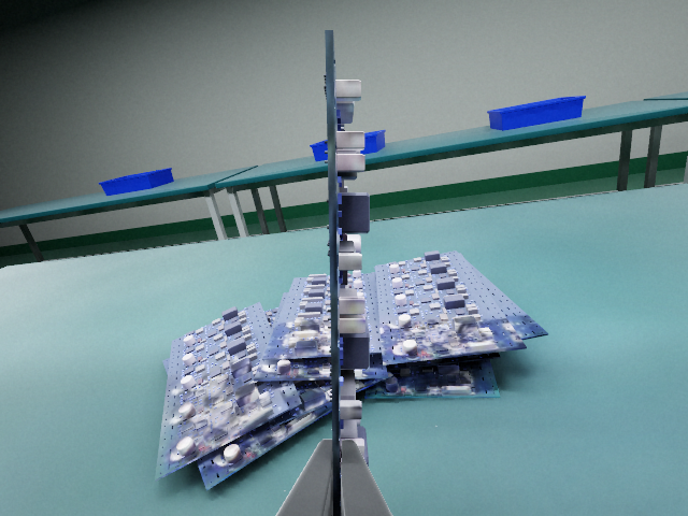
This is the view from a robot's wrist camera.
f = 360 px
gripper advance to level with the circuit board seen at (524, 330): 18.1 centimetres.
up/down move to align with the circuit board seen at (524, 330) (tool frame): 5.3 centimetres down.
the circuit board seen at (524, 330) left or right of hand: Right.
